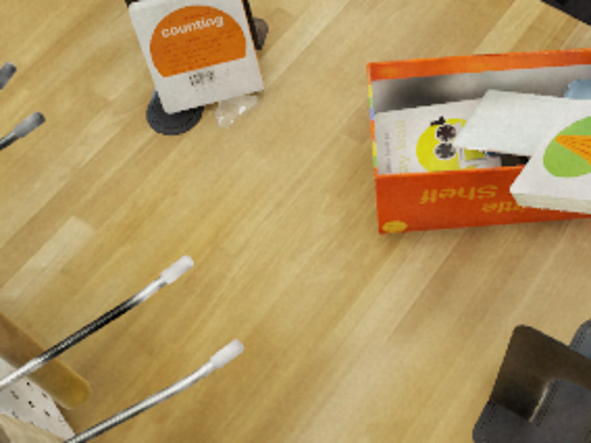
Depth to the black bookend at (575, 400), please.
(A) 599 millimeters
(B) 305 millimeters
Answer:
(A)
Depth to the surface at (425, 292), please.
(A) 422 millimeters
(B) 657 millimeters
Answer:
(B)
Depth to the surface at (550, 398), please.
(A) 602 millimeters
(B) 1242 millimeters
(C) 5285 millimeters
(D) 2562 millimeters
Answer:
(A)
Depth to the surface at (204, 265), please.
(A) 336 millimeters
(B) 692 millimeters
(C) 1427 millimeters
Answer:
(B)
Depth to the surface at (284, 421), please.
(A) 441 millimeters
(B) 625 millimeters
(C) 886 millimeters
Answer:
(B)
